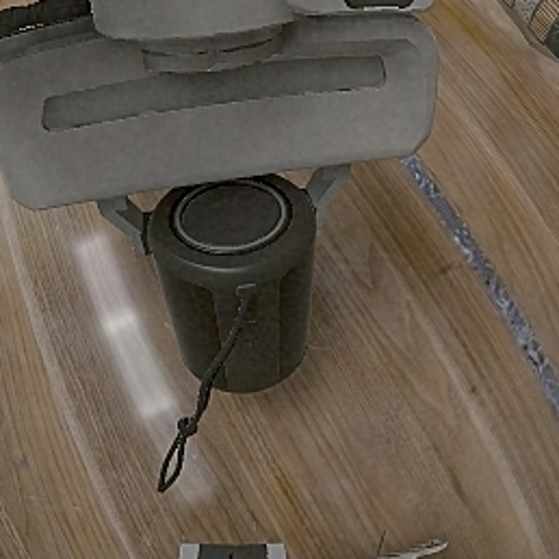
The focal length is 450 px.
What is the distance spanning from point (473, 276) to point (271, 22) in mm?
305

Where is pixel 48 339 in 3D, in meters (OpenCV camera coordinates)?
(-0.181, 0.050, 0.318)

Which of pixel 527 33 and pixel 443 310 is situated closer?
pixel 443 310

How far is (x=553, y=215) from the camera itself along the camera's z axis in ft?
1.291

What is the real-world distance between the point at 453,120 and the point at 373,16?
31.5 cm

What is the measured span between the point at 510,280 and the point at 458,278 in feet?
0.180

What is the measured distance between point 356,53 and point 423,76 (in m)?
0.032

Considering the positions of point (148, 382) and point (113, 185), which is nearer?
point (113, 185)

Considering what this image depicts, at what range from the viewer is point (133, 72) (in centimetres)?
14.7

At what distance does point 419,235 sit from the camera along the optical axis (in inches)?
14.67

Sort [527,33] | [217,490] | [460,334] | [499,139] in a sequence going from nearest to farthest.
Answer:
[217,490] < [460,334] < [499,139] < [527,33]

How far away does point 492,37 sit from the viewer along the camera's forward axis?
0.470 m

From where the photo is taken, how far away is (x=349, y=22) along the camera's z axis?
14.2cm

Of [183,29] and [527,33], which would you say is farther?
[527,33]

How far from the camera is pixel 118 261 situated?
0.343 m

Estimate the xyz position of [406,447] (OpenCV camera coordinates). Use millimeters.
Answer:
(99, 128, 318)

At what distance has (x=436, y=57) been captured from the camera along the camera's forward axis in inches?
6.44

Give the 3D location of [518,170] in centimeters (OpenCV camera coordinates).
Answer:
(24.9, -10.6, 40.6)

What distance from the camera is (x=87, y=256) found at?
1.121ft

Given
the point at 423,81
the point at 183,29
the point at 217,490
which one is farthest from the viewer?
the point at 217,490

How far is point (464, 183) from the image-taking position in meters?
0.394

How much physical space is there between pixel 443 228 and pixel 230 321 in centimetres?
25.5

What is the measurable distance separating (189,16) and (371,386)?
0.935 feet
